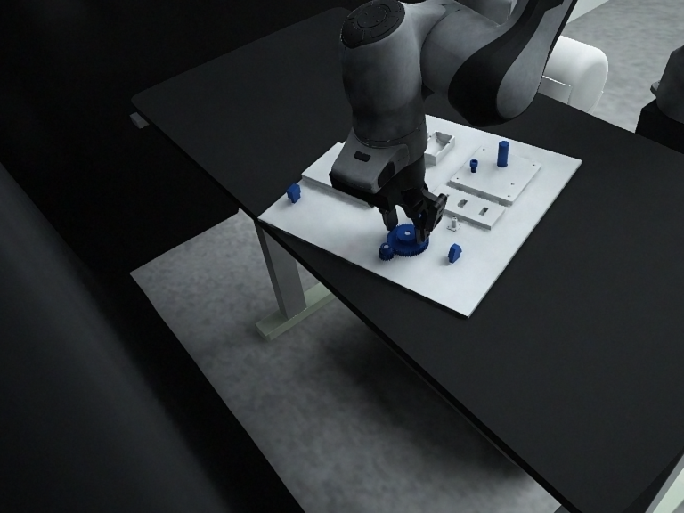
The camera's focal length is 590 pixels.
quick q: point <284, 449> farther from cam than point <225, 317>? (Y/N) N
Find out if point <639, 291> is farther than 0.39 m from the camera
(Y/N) Y
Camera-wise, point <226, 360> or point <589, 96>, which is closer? point <589, 96>
